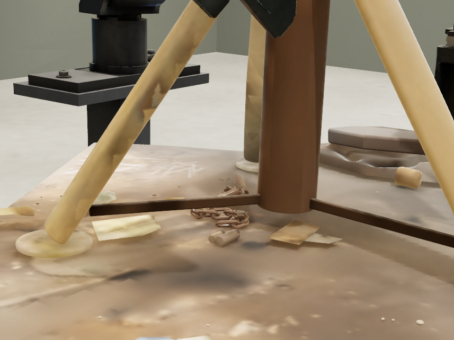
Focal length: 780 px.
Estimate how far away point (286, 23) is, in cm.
31.4
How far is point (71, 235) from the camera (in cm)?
45.0
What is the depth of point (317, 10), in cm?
43.6
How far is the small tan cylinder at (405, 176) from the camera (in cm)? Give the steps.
Real size ~ 2.0 cm
Opposite edges: (395, 174), (421, 180)
Size in pixels = sqrt((421 - 395)**2 + (180 - 174)**2) = 27 px
Depth = focal length * real size / size in pixels = 780 * 2.0 / 27 = 57.8 cm
